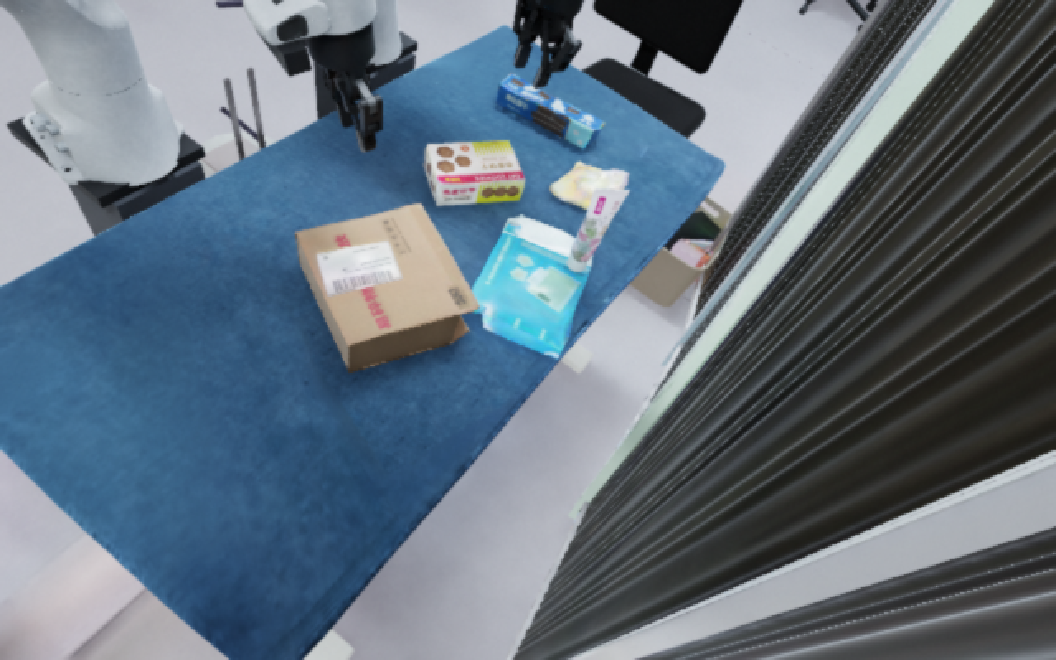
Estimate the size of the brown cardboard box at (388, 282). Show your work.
Physical size ≈ 21.3 cm
Edges: (359, 217), (420, 353)
Size in the image = sqrt((420 - 359)^2 + (353 - 217)^2) = 149 px
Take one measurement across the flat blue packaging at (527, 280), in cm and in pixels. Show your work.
Physical size ≈ 15.8 cm
Edges: (485, 263), (577, 302)
Size in the image = sqrt((577 - 485)^2 + (302 - 263)^2) = 100 px
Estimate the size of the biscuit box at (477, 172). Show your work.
Physical size ≈ 16.0 cm
Edges: (426, 175), (521, 170)
Size in the image = sqrt((521 - 426)^2 + (175 - 170)^2) = 95 px
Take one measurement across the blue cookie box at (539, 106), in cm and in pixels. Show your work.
Physical size ≈ 21.2 cm
Edges: (498, 85), (595, 136)
Size in the image = sqrt((595 - 498)^2 + (136 - 85)^2) = 110 px
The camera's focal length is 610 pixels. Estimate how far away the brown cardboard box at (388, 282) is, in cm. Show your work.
Depth = focal length * physical size / size in the image = 610 * 21.3 / 149 = 87.2 cm
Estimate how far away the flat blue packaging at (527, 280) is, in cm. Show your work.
Depth = focal length * physical size / size in the image = 610 * 15.8 / 100 = 96.4 cm
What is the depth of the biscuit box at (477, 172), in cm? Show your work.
Depth = focal length * physical size / size in the image = 610 * 16.0 / 95 = 102.7 cm
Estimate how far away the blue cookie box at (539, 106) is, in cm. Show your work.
Depth = focal length * physical size / size in the image = 610 * 21.2 / 110 = 117.6 cm
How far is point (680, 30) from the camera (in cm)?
170.7
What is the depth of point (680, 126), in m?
1.763
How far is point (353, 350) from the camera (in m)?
0.770
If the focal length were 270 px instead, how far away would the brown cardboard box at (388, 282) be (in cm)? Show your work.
Depth = focal length * physical size / size in the image = 270 * 21.3 / 149 = 38.6 cm
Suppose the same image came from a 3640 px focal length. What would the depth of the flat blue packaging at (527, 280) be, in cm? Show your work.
Depth = focal length * physical size / size in the image = 3640 * 15.8 / 100 = 575.1 cm
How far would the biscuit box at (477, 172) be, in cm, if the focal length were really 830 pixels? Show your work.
Depth = focal length * physical size / size in the image = 830 * 16.0 / 95 = 139.8 cm
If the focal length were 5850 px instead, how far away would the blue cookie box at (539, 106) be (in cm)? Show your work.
Depth = focal length * physical size / size in the image = 5850 * 21.2 / 110 = 1127.5 cm
